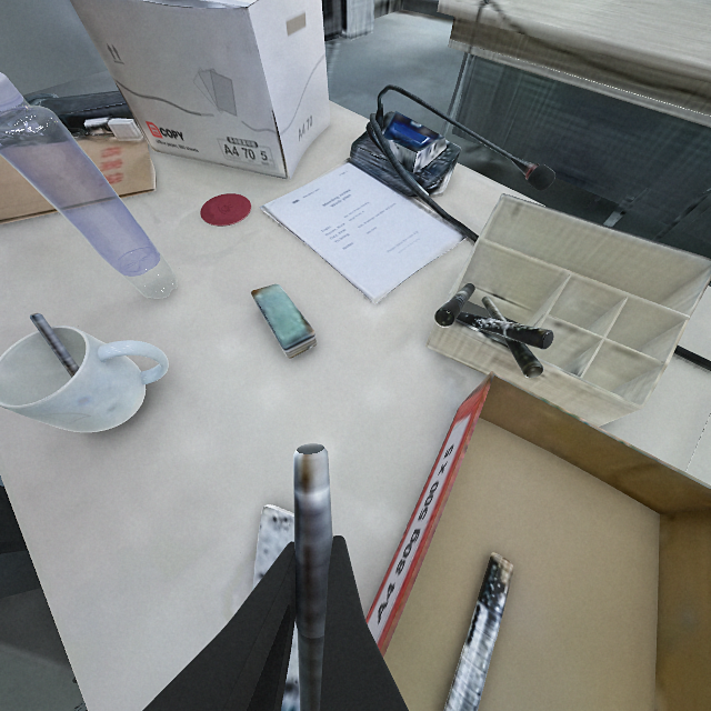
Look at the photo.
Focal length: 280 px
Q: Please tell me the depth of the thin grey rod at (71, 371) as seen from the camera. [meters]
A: 0.286 m
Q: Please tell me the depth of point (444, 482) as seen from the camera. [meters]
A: 0.246 m
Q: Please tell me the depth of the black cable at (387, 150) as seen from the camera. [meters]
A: 0.530 m
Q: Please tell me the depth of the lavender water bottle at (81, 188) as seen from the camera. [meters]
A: 0.277 m
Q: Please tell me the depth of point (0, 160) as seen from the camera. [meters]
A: 0.580 m
